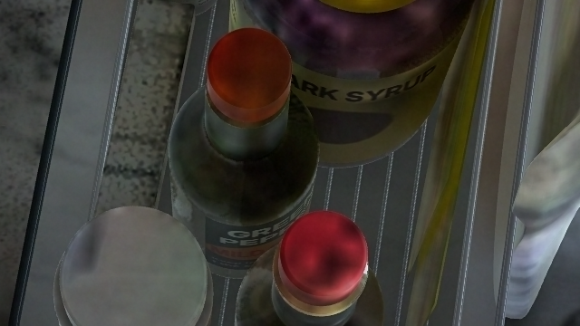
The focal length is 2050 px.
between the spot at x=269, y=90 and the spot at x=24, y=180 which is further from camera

The spot at x=24, y=180

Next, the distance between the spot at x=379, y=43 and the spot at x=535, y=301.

17 cm

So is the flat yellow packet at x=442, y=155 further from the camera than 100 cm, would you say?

No

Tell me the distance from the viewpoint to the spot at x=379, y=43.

63 cm

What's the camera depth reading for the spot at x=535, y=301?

75 cm

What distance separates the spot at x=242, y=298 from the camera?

64 cm

